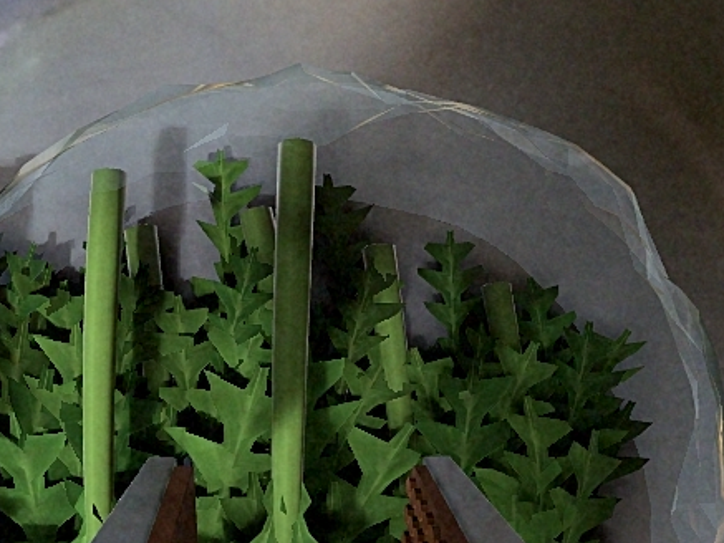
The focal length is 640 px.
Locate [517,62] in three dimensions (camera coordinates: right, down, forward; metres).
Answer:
(0.049, -0.066, 0.191)

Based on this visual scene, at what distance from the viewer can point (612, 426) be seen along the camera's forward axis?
0.174 metres

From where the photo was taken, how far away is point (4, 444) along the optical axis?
13.7cm

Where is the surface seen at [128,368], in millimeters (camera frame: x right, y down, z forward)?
(-58, 23, 152)

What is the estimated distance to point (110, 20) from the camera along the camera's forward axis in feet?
0.575

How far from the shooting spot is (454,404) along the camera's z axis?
156mm

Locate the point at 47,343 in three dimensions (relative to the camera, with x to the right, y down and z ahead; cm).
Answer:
(-7.8, 1.6, 14.5)

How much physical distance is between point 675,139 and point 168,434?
0.181 metres

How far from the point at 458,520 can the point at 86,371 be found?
0.087 meters

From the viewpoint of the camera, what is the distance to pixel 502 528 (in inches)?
2.97

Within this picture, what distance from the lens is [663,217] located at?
19.0 centimetres

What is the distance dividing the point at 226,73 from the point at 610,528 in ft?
0.568

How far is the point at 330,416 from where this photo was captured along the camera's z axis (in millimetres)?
154

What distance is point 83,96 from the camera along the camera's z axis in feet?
0.558

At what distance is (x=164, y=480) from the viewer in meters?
0.085
